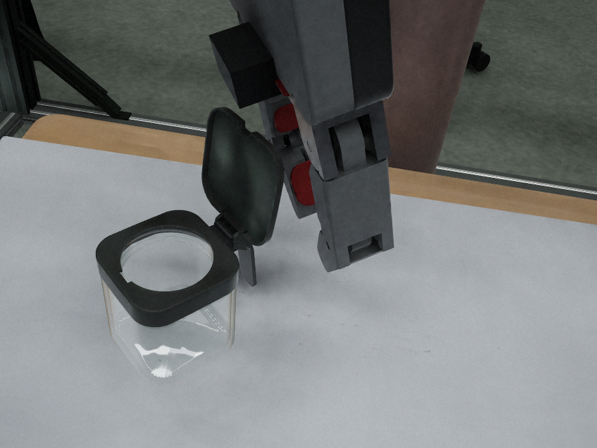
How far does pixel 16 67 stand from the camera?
1.595 meters

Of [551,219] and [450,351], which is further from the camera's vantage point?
[551,219]

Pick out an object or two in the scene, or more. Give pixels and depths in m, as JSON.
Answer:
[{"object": "clear jar", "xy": [155, 330], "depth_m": 0.388}]

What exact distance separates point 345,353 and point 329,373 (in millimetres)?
21

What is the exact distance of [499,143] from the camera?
5.976ft

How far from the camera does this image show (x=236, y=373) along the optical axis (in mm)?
445

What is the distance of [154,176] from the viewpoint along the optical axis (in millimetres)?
588

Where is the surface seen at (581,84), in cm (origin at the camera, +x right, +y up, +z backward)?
(90.1, 44.4, -210.9)

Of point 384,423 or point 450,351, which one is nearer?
point 384,423

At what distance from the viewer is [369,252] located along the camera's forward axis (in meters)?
0.399

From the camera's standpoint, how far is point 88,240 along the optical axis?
52.3 cm

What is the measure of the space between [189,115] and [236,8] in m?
1.442

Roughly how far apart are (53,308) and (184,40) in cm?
174.4

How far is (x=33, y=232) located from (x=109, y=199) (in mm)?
68

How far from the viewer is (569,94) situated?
2.053 meters

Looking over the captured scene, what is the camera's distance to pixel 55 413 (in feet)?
1.348

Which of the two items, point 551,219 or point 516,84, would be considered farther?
point 516,84

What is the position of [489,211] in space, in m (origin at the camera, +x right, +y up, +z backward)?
(0.172, 0.011, -0.594)
